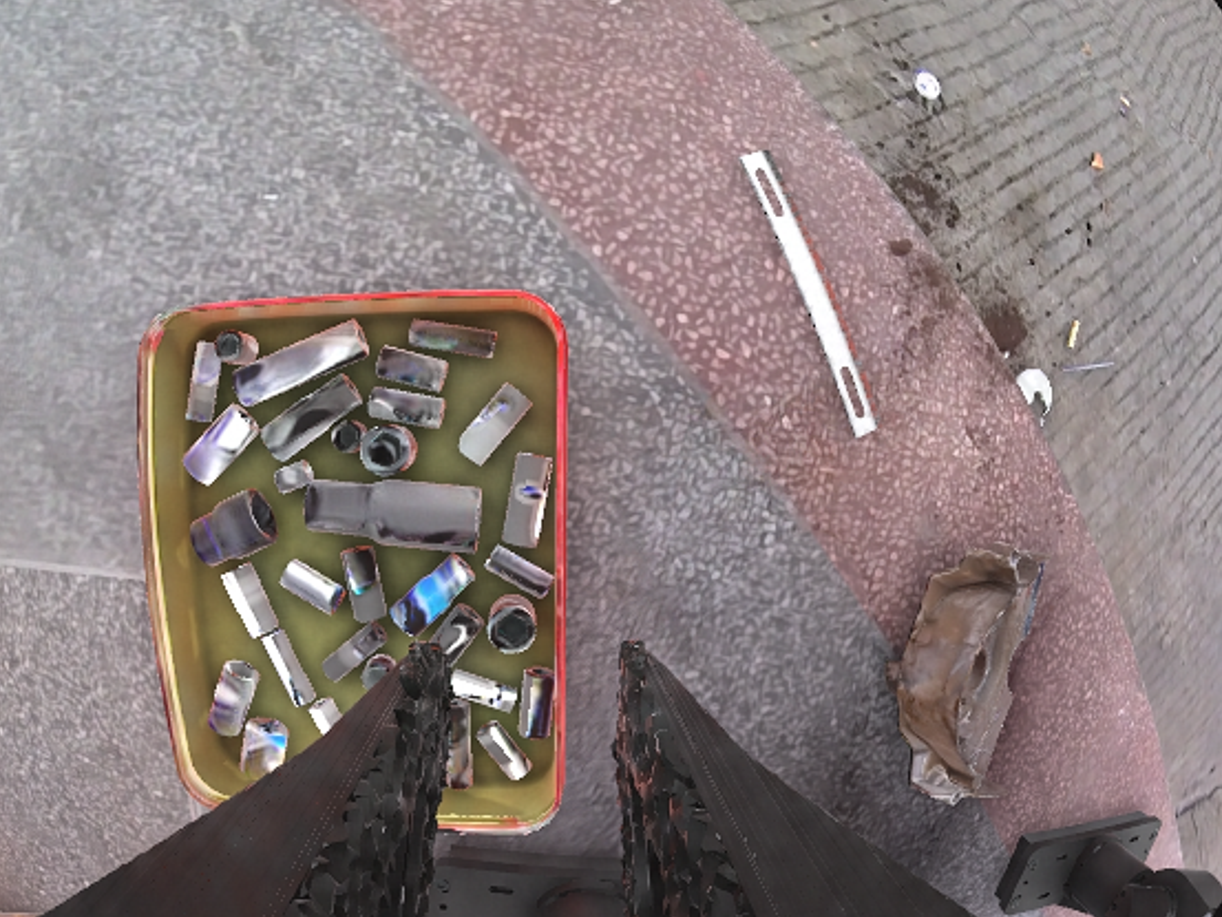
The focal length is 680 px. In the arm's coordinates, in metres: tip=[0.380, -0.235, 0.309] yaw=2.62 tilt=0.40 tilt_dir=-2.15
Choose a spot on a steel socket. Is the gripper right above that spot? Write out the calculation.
Steel socket: at (248, 586)
Going straight down, the gripper lands at: (527, 499)
Error right in the image ~ -0.156 m
Error up in the image ~ -0.053 m
Image right, in the arm's axes = (cos(yaw), sin(yaw)) = (cos(2.62), sin(2.62)) = (-0.867, 0.498)
Image up, in the arm's axes = (-sin(yaw), cos(yaw)) = (-0.498, -0.867)
Move = error right * image right + error up * image up = -0.156 * (-0.867, 0.498) + (-0.053) * (-0.498, -0.867) = (0.162, -0.032) m
New position = tip + move = (0.380, -0.235) + (0.162, -0.032) = (0.542, -0.267) m
Length of the move = sqrt(0.162**2 + (-0.032)**2) = 0.165 m
Lined up (within 0.02 m)? 0.165 >= 0.02, so no
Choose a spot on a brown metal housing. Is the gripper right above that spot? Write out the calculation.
Brown metal housing: at (977, 624)
Going straight down, the gripper lands at: (527, 499)
Error right in the image ~ 0.258 m
Error up in the image ~ -0.064 m
Image right, in the arm's axes = (cos(yaw), sin(yaw)) = (cos(2.62), sin(2.62)) = (-0.867, 0.498)
Image up, in the arm's axes = (-sin(yaw), cos(yaw)) = (-0.498, -0.867)
Move = error right * image right + error up * image up = 0.258 * (-0.867, 0.498) + (-0.064) * (-0.498, -0.867) = (-0.192, 0.184) m
New position = tip + move = (0.380, -0.235) + (-0.192, 0.184) = (0.188, -0.051) m
Length of the move = sqrt((-0.192)**2 + 0.184**2) = 0.266 m
Lined up (within 0.02 m)? 0.266 >= 0.02, so no
